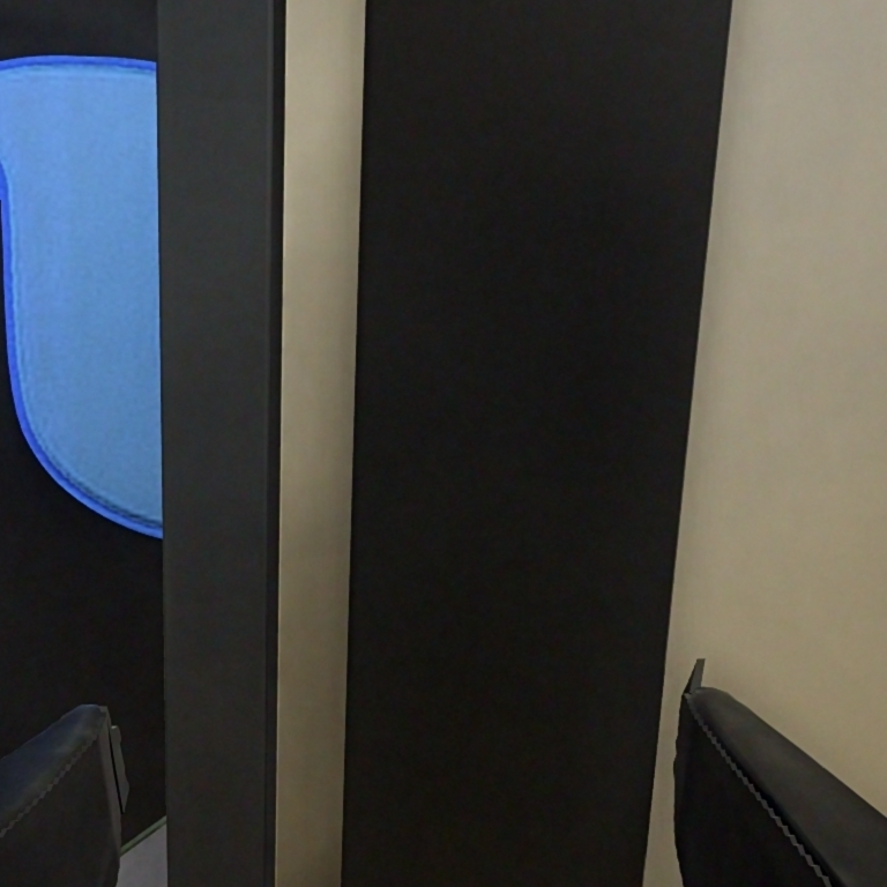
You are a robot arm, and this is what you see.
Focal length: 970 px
Operator: fingers -> point [303, 151]: lateral, vertical, depth? A rough figure will do. Spell it out.
Robot: One centimetre to the left / five centimetres up / five centimetres forward
Operator: Follow the gripper's pointing line: does it get within 2.7 centimetres of point [433, 180]? Reply YES or NO.
Robot: NO
Operator: Should the hand be moved left or right to match up with point [603, 60]?
Robot: Right
